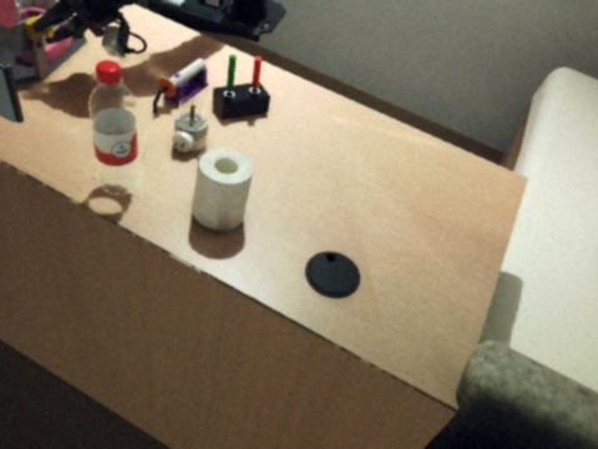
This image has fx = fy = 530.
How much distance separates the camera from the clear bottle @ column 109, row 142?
733 millimeters.

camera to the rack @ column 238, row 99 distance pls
977 millimeters.

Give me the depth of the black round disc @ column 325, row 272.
777 millimeters.

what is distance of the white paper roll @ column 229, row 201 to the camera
759 millimeters.

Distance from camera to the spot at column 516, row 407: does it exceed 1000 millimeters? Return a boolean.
False

